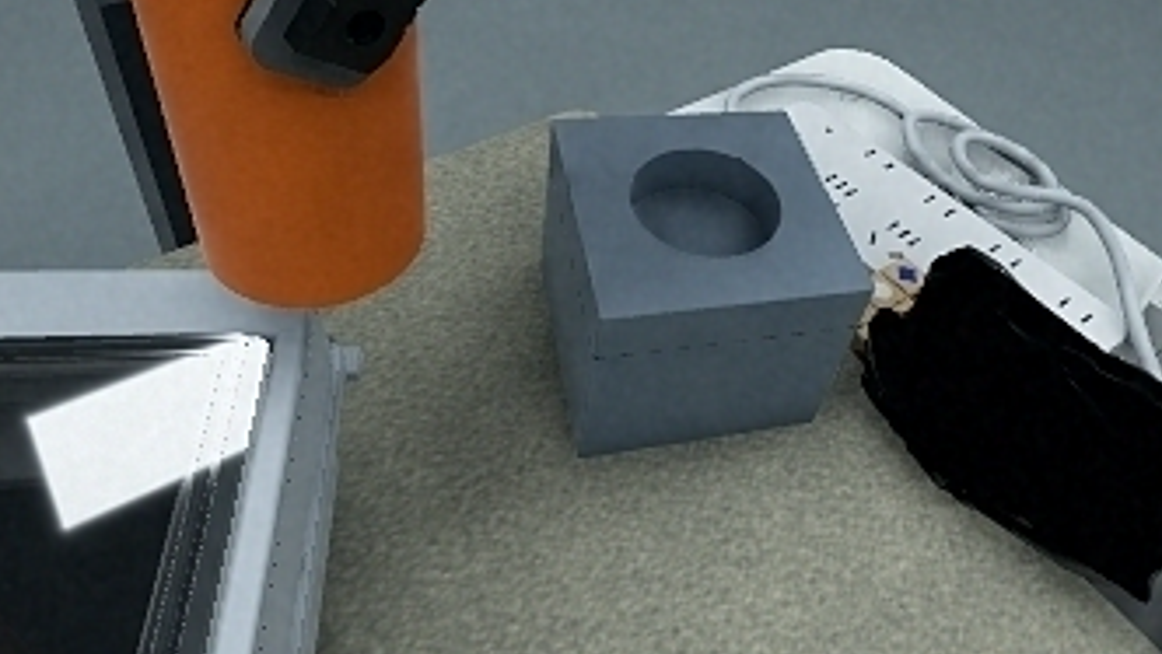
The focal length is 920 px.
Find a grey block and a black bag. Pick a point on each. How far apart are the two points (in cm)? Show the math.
Grey block: pixel (677, 292), depth ≈ 28.2 cm
Black bag: pixel (1006, 386), depth ≈ 32.0 cm
Gap in the image plane ≈ 11.9 cm
Depth gap = 32.0 - 28.2 = 3.8 cm
Distance = √(gap in the image plane² + depth gap²) = √(11.9² + 3.8²) = 12.5 cm
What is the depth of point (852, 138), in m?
0.510
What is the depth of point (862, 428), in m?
0.355
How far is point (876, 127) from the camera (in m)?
0.573
